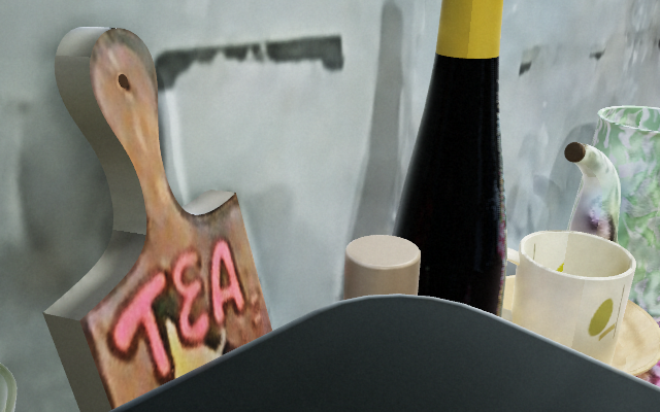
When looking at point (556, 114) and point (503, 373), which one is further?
point (556, 114)

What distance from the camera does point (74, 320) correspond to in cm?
24.5

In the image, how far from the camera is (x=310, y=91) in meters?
0.383

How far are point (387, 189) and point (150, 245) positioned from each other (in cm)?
21.5

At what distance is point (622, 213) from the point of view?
1.850ft

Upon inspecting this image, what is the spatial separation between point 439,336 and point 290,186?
0.276 metres

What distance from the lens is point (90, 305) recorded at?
0.252 meters

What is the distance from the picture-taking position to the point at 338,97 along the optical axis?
0.400m

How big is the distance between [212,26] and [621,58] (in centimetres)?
48.7

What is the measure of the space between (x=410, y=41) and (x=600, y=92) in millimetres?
305

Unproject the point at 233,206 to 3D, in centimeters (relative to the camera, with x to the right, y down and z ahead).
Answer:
(-5.2, 0.0, 34.8)

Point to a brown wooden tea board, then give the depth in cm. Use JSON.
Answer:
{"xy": [140, 288], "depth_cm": 27.6}

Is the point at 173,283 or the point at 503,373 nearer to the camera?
the point at 503,373

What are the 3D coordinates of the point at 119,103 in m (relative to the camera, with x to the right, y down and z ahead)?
(-0.089, -0.043, 0.272)

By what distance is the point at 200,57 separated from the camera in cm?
32.7

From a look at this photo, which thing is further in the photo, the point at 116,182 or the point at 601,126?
the point at 601,126

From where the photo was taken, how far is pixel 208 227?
326 millimetres

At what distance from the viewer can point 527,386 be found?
4.42 inches
